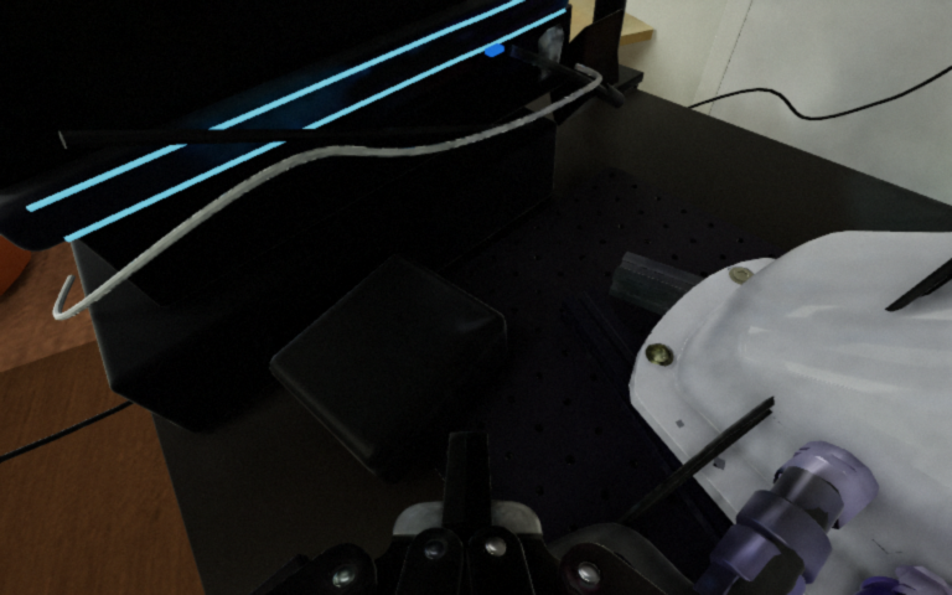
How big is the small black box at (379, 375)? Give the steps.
True span ≈ 11.1 cm
Opposite edges: (327, 428), (464, 291)
Apparent span = √((464 − 327)² + (428 − 291)²) = 194 px
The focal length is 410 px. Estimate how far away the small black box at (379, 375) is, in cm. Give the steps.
Depth = focal length × true span ÷ apparent span = 410 × 11.1 ÷ 194 = 23.5 cm
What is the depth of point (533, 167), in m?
0.359
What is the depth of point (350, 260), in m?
0.284
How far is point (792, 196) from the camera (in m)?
0.372
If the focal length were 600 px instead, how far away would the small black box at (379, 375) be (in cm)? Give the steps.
Depth = focal length × true span ÷ apparent span = 600 × 11.1 ÷ 194 = 34.3 cm
